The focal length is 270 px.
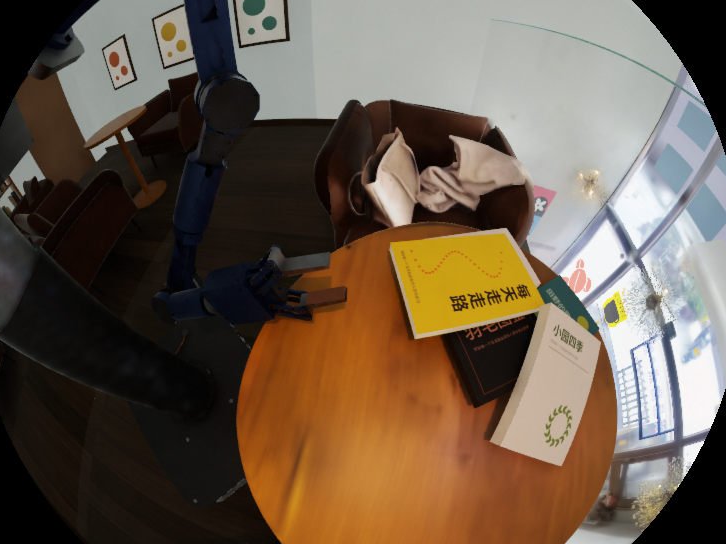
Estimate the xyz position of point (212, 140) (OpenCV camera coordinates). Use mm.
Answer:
(-186, -164, 266)

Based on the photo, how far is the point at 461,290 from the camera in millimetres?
381

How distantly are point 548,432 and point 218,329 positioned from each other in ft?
2.838

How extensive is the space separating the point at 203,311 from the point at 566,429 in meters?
0.573

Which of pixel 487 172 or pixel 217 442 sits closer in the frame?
pixel 217 442

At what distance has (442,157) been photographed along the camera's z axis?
1.141 meters

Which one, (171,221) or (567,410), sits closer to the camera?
(567,410)

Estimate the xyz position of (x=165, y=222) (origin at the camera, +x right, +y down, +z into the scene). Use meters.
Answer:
(-1.434, -0.361, 1.539)

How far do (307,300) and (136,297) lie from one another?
60.89 inches

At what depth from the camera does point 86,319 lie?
24.4 cm

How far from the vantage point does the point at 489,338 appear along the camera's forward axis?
0.352 metres

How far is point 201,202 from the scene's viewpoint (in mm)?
306

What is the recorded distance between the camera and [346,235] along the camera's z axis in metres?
1.014

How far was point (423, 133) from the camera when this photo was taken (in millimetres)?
1082

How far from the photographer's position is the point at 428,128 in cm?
106.6

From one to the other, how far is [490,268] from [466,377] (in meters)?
0.186

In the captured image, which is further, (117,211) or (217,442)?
(117,211)
